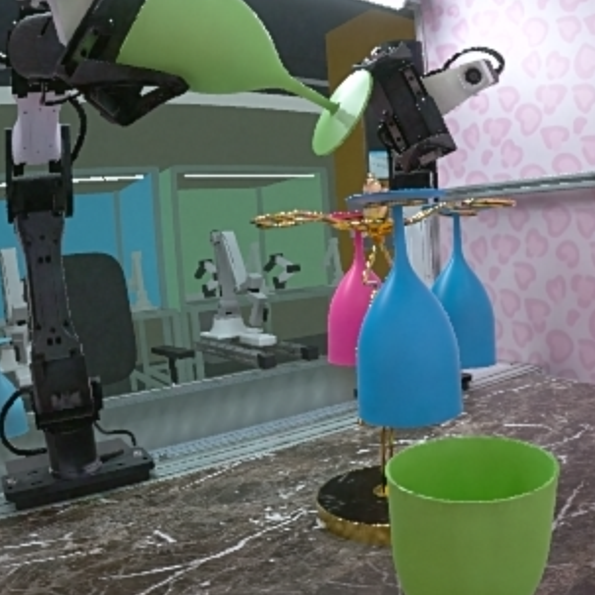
<question>From this vantage point, how far off is the green wine glass at pixel (218, 55)?</question>
<answer>That's 34.2 cm.</answer>
<question>Where along the depth axis is pixel (474, 566), counting from the camera?</question>
<answer>It's about 21.1 cm away.</answer>
<question>What is the depth value of pixel (336, 358)?</question>
<answer>Pixel (336, 358) sits about 62.2 cm away.</answer>
